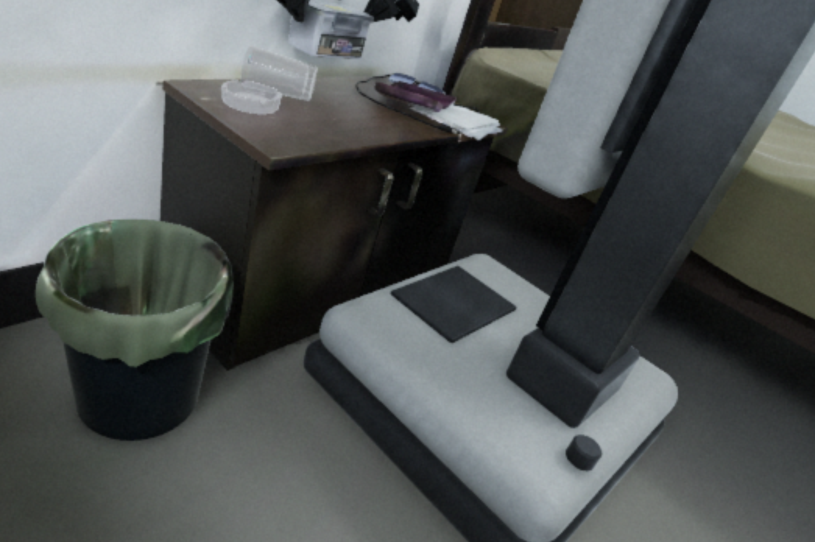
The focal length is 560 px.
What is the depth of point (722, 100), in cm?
61.3
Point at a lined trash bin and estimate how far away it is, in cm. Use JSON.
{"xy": [97, 290], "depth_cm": 87.1}
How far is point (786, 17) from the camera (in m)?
0.559
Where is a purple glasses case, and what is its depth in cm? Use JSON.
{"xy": [404, 94], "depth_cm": 107.7}
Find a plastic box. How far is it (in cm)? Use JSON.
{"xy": [320, 24], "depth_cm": 99.5}
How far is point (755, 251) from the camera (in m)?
0.971
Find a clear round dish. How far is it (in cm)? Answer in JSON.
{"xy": [253, 102], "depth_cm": 88.5}
